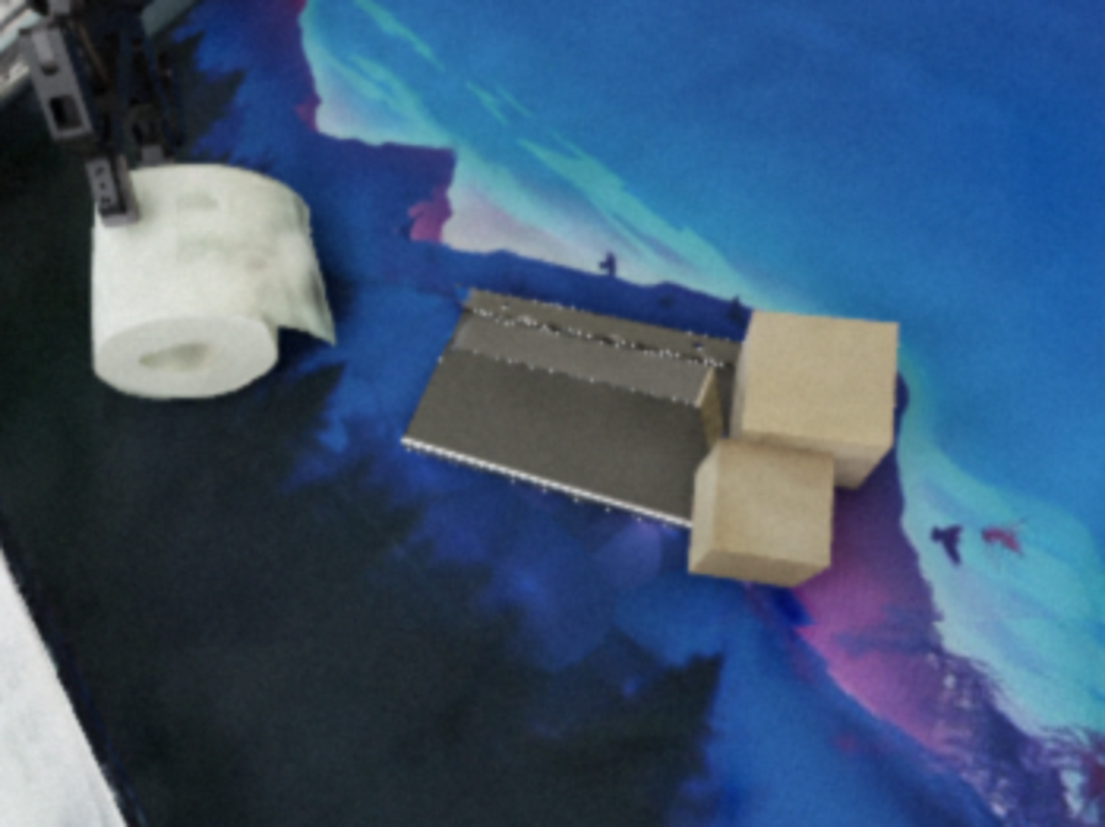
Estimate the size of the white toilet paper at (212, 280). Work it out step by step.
Real size ≈ 13.5 cm
Endpoints: (91, 280), (322, 280)
Size in pixels = 322 - 91 = 231 px
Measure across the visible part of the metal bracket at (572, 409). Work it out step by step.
Real size ≈ 10.0 cm
Endpoints: (548, 492), (601, 316)
Size in pixels = √((601 - 548)² + (492 - 316)²) = 184 px
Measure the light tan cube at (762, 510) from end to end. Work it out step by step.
Real size ≈ 6.3 cm
Endpoints: (757, 580), (768, 445)
Size in pixels = √((768 - 757)² + (580 - 445)²) = 135 px
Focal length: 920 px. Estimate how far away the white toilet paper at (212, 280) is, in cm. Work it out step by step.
Distance from the camera = focal length × real size / size in pixels = 920 × 13.5 / 231 = 53.8 cm
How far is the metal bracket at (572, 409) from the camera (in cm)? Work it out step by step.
Distance from the camera = focal length × real size / size in pixels = 920 × 10.0 / 184 = 50.0 cm
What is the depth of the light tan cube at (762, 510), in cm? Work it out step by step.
Distance from the camera = focal length × real size / size in pixels = 920 × 6.3 / 135 = 42.9 cm
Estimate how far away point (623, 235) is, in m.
0.532
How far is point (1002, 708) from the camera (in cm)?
38.3
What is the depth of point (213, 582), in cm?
54.8
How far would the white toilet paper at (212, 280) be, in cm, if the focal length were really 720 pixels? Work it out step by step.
Distance from the camera = focal length × real size / size in pixels = 720 × 13.5 / 231 = 42.1 cm
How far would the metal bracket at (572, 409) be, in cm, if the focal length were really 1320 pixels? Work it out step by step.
Distance from the camera = focal length × real size / size in pixels = 1320 × 10.0 / 184 = 71.7 cm
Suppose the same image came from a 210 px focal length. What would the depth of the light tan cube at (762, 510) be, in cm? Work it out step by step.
Distance from the camera = focal length × real size / size in pixels = 210 × 6.3 / 135 = 9.8 cm
